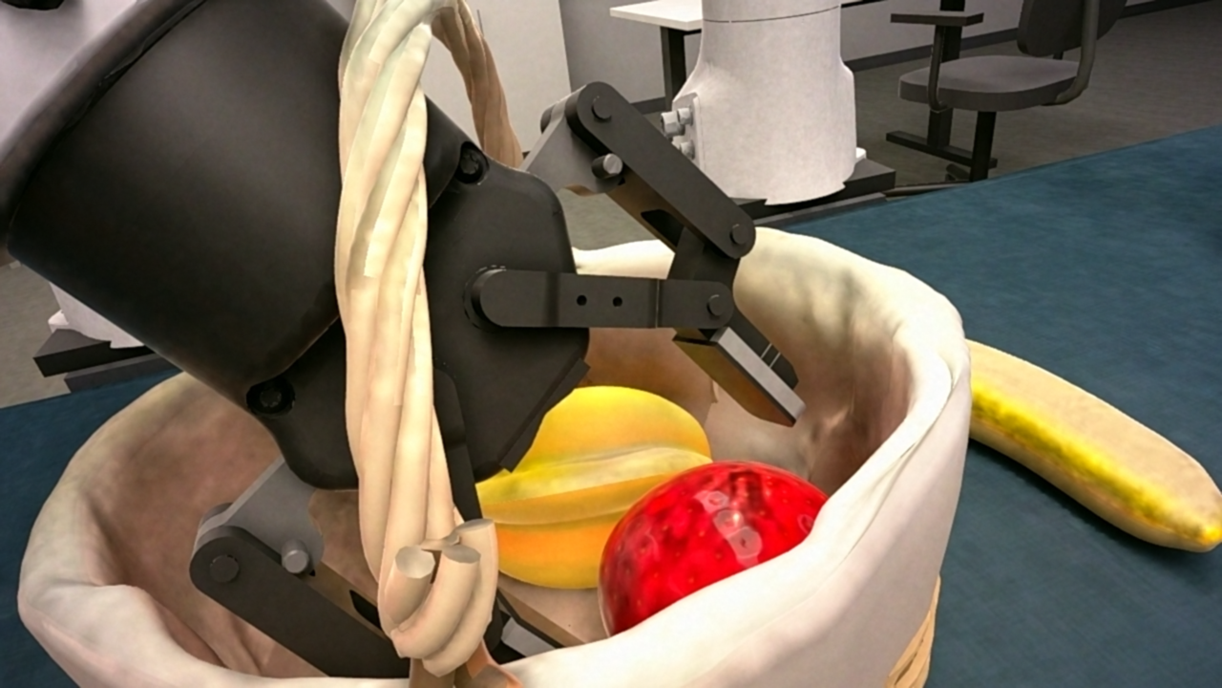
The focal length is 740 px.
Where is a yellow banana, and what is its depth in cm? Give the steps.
Position in the image: (1075, 451)
Edges: (1063, 490), (1113, 407)
Span in the image = sqrt((1113 - 1063)^2 + (490 - 407)^2) = 97 px
Real span ≈ 3.8 cm
Distance from the camera = focal length * real span / span in the image = 740 * 3.8 / 97 = 29.0 cm
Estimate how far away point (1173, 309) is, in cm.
42.0
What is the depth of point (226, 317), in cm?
12.5
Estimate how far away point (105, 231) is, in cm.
11.7
